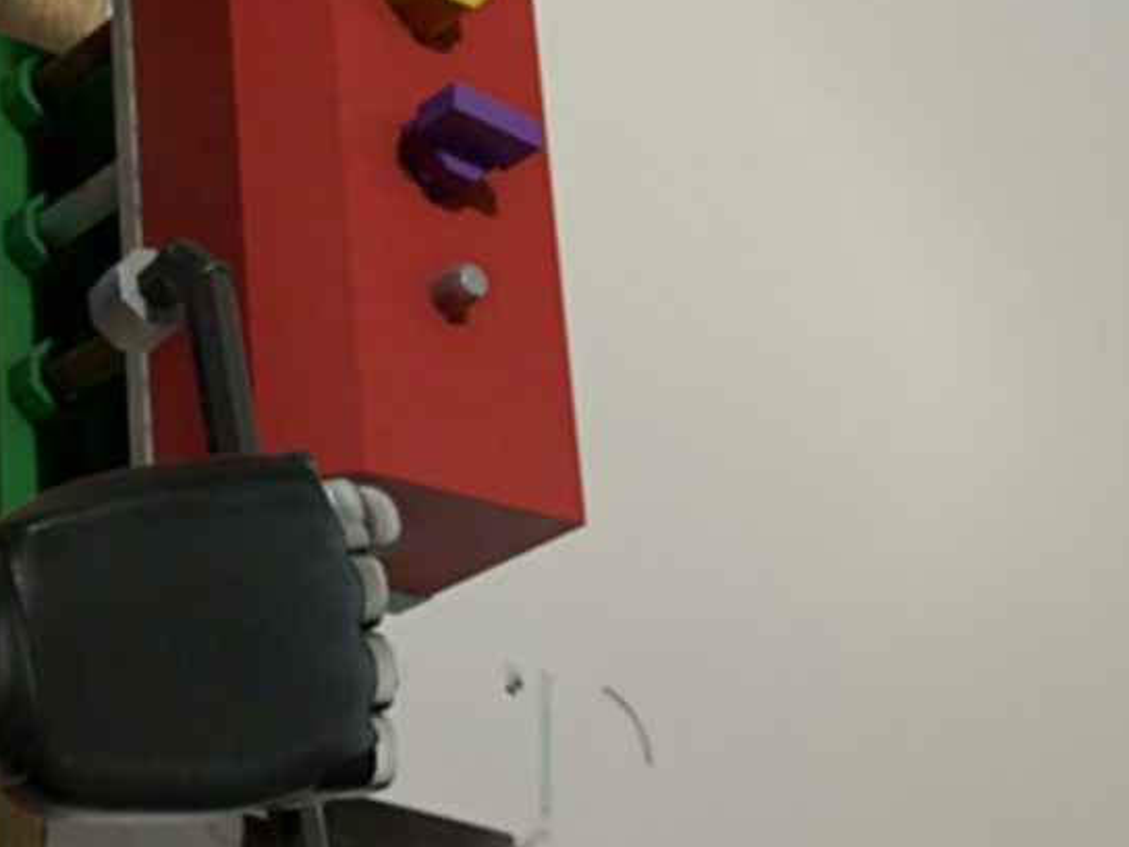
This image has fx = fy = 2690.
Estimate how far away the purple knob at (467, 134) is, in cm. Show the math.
True size ≈ 3.5 cm
Edges: (409, 170), (509, 108)
Size in the image = √((509 - 409)² + (170 - 108)²) = 118 px
Distance from the camera = focal length × true size / size in the image = 2690 × 3.5 / 118 = 79.8 cm
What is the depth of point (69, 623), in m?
0.569
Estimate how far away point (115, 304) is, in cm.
72.6
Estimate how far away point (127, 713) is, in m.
0.575
